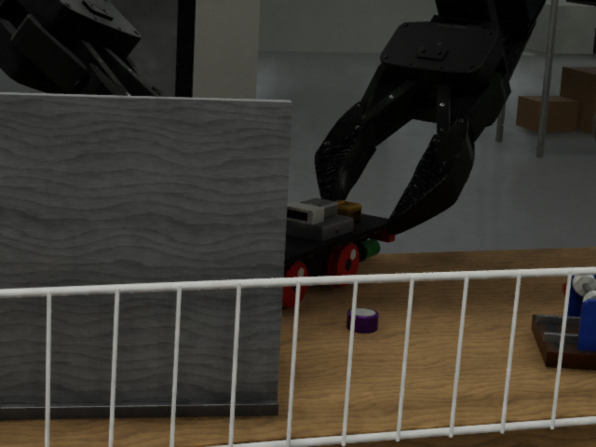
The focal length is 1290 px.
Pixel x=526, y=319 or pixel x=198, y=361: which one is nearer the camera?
Pixel x=198, y=361 is closest.
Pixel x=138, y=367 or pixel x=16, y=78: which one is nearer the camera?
Pixel x=138, y=367 is closest.
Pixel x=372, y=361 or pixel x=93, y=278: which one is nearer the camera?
Pixel x=93, y=278 is closest.
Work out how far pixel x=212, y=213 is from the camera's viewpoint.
The depth is 57.7 centimetres.
